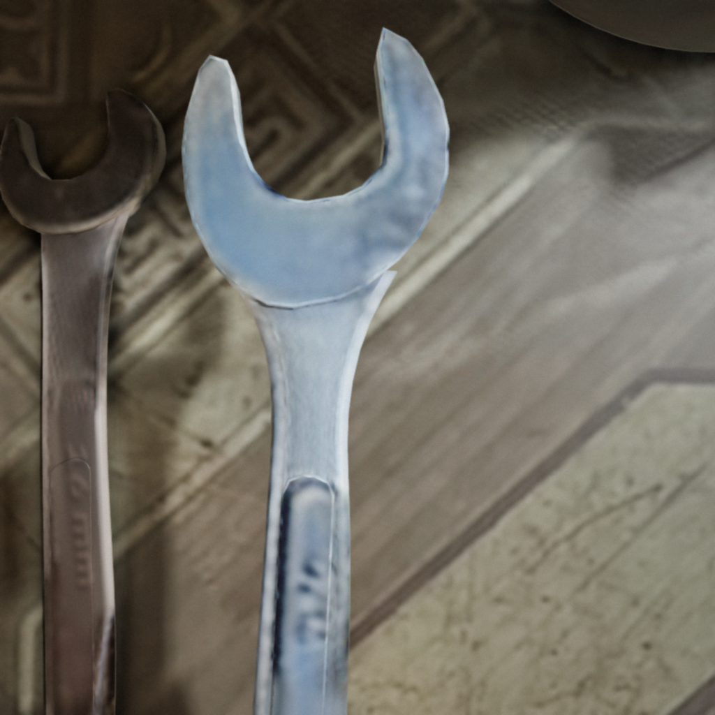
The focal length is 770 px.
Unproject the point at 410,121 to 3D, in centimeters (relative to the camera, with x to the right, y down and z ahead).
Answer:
(0.6, -2.5, 8.2)

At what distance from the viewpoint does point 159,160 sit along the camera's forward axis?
155 millimetres

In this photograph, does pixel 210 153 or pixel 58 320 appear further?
pixel 58 320

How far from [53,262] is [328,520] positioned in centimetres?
9.8

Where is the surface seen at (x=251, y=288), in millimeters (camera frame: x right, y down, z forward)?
(-11, -7, 82)

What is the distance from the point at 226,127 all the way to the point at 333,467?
0.126ft

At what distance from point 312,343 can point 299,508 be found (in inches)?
0.72

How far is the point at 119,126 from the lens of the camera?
0.153 meters

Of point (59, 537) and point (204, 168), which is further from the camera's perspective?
point (59, 537)

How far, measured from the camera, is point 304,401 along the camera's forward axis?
0.084 m

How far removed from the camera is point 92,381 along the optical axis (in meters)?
0.155

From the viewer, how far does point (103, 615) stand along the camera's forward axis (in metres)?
0.156

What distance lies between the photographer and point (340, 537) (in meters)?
0.085

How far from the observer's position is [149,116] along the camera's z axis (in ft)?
0.500

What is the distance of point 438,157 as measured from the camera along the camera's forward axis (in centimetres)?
8.3

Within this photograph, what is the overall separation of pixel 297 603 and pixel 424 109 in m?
0.055
